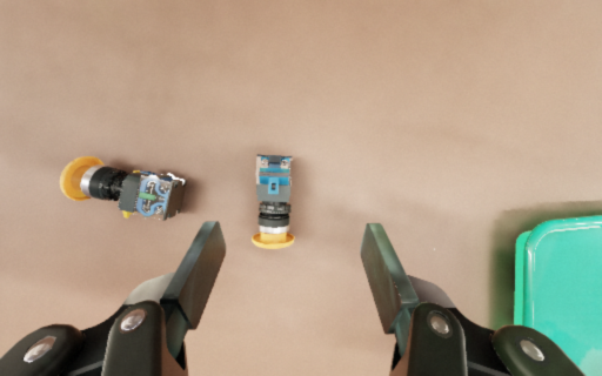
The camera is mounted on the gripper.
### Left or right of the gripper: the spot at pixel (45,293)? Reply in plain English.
With respect to the fingers, the spot at pixel (45,293) is located on the left.

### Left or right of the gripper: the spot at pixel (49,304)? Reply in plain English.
With respect to the fingers, the spot at pixel (49,304) is located on the left.

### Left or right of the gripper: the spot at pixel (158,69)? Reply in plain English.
With respect to the fingers, the spot at pixel (158,69) is located on the left.

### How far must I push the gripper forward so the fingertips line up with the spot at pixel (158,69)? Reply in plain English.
Depth-wise, along the approach, the spot at pixel (158,69) lies in front of the fingers by 137 mm.

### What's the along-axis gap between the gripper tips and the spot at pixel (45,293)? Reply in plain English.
The fingertips would draw even with the spot at pixel (45,293) after a forward move of 37 mm.

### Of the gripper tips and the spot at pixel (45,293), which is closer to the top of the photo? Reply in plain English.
The gripper tips are nearer the top of the photo than the spot at pixel (45,293).

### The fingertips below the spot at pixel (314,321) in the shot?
No.

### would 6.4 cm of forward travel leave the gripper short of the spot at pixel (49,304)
no

